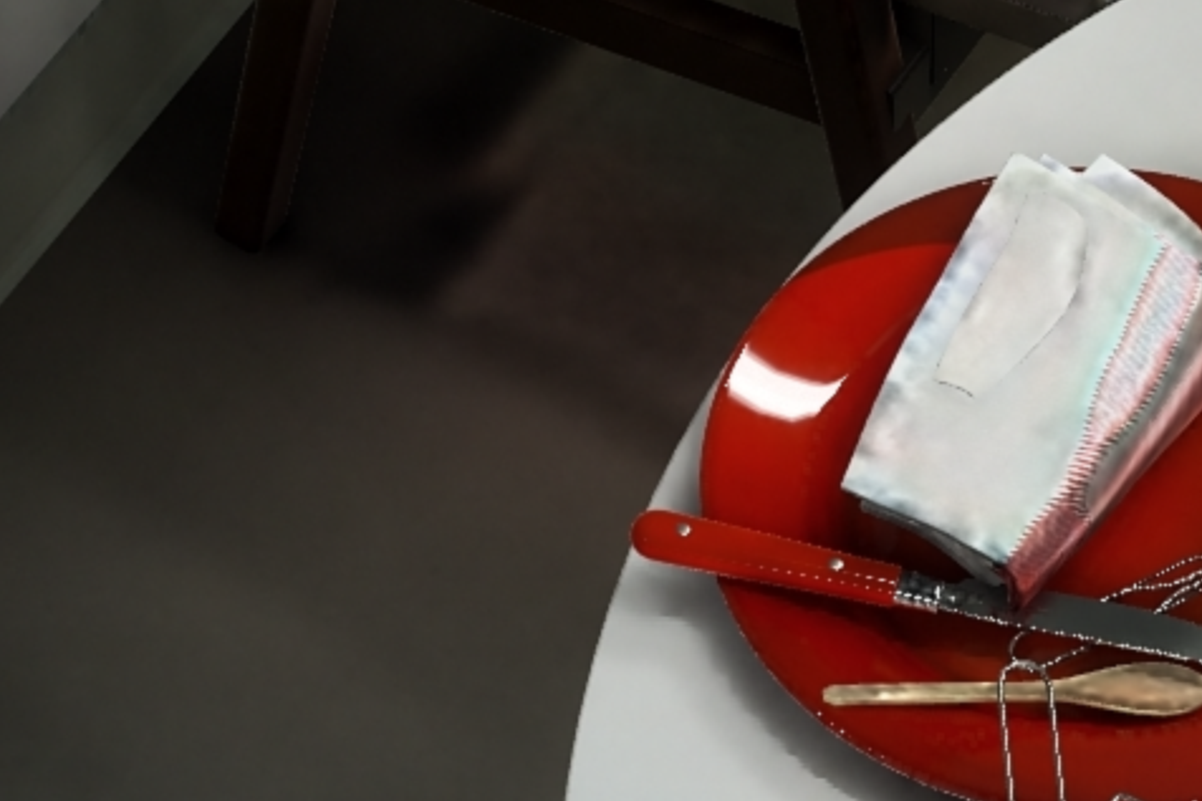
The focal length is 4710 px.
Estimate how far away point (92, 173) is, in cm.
259.0
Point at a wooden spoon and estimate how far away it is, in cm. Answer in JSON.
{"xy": [1178, 698], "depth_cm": 149.3}
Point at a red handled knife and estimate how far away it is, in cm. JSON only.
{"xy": [917, 592], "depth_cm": 150.0}
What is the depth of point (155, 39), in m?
2.601
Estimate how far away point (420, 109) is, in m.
2.619
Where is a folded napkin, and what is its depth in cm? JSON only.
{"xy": [1117, 276], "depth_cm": 156.3}
